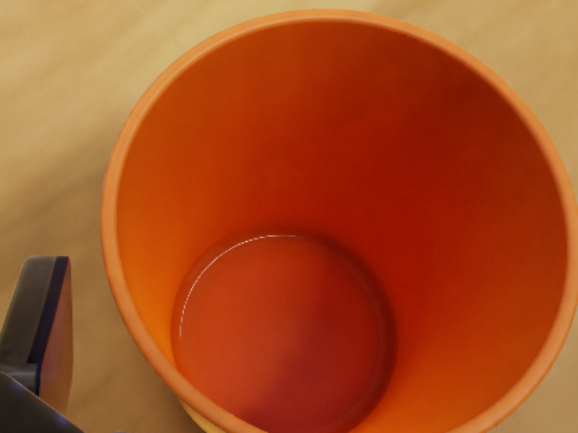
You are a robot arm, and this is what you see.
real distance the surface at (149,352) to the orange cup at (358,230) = 9.5 centimeters
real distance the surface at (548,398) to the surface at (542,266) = 8.2 centimeters
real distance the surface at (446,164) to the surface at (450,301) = 3.0 centimeters
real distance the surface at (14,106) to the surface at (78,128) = 1.8 centimeters
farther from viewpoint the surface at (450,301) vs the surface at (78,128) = the surface at (78,128)
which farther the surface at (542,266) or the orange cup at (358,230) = the orange cup at (358,230)
